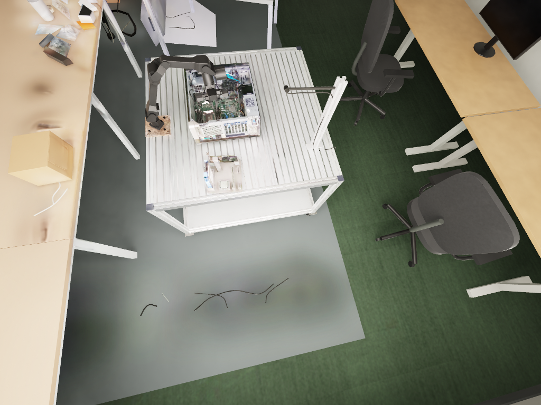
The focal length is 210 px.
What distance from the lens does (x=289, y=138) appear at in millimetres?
1434

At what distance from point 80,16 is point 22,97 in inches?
31.72

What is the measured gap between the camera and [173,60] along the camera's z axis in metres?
1.027

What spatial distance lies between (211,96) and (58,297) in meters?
1.334

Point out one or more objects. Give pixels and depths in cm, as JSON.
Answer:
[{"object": "white cylinder", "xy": [40, 8], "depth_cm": 167.2}, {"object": "dark box", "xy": [52, 52], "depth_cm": 159.7}, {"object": "parts holder", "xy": [222, 174], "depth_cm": 131.1}, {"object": "carton", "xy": [44, 161], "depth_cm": 117.7}]

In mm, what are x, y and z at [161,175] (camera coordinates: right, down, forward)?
(-656, -161, 1293)

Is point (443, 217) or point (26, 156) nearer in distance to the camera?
point (26, 156)

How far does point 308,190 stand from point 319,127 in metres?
0.908

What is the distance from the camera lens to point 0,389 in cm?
98.3

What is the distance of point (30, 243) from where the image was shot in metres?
1.194

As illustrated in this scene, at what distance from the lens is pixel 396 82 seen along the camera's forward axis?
84.61 inches

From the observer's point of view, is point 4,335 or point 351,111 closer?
point 4,335

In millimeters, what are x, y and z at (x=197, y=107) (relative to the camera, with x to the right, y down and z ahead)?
(-481, -624, 1406)

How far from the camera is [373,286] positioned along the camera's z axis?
1957mm

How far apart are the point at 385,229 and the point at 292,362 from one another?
1466 mm

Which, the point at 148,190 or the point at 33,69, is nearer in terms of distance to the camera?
the point at 148,190

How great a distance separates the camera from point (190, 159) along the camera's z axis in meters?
1.340

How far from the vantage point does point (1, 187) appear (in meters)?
1.286
